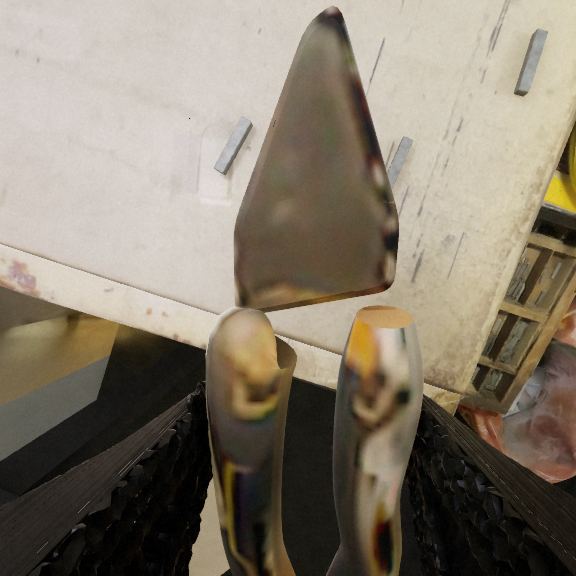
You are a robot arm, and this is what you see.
end-effector offset to the grey metal bar seen at column 525, row 69 - 8.2cm to the right, 9.3cm up, 7.9cm forward
